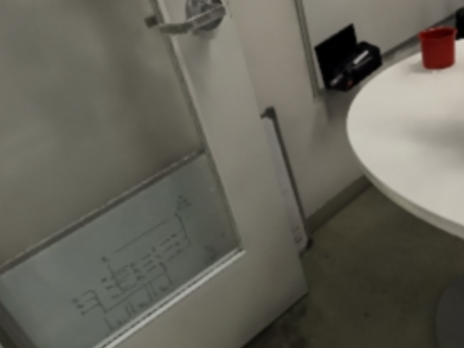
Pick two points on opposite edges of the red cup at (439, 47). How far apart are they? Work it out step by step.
Actual size ≈ 7.7 cm
Opposite edges: (422, 50), (455, 46)
Apparent size = √((455 - 422)² + (50 - 46)²) = 33 px
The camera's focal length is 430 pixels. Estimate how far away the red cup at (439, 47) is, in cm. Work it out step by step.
Depth = focal length × actual size / apparent size = 430 × 7.7 / 33 = 100.3 cm
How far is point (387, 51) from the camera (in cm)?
170.6
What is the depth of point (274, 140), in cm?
143.7
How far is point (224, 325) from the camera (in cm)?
124.6
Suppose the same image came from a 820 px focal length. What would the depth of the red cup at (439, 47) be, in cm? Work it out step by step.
Depth = focal length × actual size / apparent size = 820 × 7.7 / 33 = 191.3 cm
